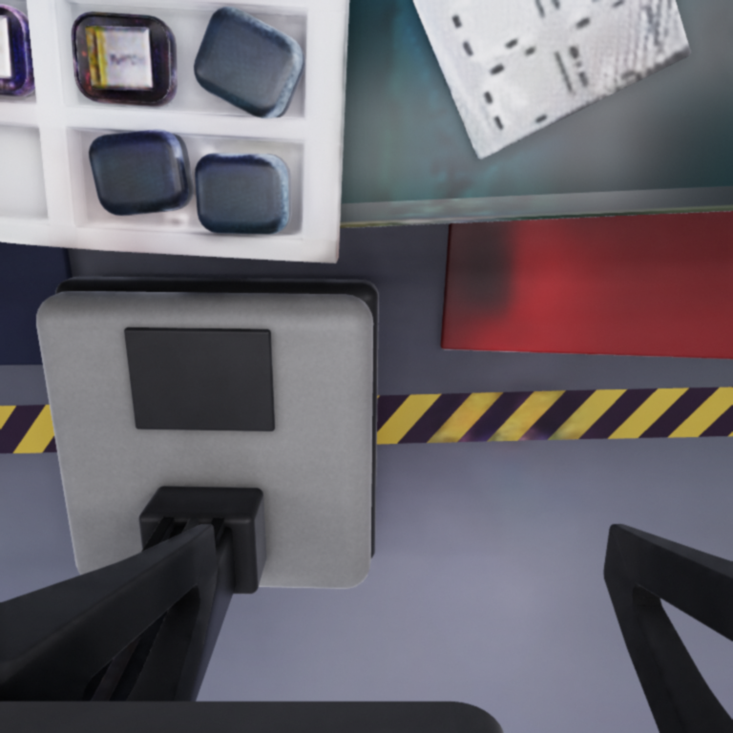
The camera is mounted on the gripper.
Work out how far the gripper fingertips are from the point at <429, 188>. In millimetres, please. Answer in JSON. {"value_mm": 231}
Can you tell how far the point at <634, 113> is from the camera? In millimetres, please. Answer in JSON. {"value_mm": 314}
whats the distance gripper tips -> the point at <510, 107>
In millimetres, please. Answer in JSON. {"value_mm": 250}
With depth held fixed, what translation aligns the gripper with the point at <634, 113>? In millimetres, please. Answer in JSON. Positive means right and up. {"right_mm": 125, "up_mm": 108}
